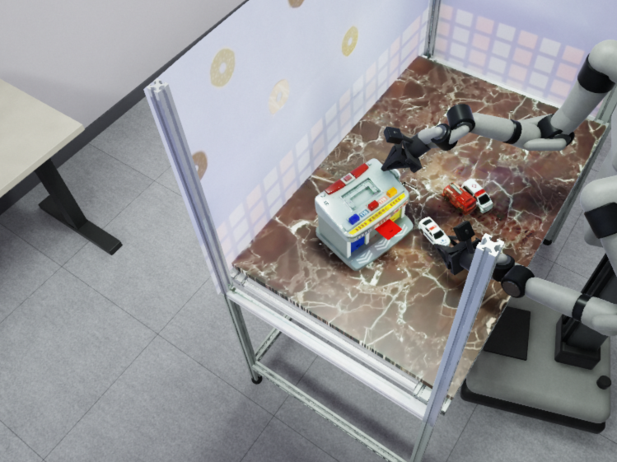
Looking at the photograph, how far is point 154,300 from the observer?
2.502 m

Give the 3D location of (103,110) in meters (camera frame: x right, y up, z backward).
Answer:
(-1.082, 0.634, -3.087)

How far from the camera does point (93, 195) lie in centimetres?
286.9

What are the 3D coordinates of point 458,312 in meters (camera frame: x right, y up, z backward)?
(0.256, -0.139, -1.000)

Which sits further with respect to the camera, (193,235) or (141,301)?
(193,235)

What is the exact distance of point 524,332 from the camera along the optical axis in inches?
82.93

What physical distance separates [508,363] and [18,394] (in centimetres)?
185.5

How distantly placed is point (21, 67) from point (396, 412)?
2.156m

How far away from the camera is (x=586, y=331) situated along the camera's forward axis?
6.182 feet

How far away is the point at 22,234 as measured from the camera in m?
2.752

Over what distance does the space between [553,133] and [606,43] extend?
0.894 feet

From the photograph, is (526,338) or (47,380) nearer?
(526,338)

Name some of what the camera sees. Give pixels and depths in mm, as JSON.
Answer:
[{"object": "grey toy garage", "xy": [374, 203], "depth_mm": 1591}, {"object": "white police car", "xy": [426, 228], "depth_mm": 1630}, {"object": "white ambulance", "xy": [476, 189], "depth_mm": 1739}]

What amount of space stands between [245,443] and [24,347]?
3.346ft

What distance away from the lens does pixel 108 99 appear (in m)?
3.079

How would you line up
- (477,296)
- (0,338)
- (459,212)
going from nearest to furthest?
(477,296)
(459,212)
(0,338)

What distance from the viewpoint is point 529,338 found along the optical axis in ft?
6.883

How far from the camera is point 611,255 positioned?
1.213 m
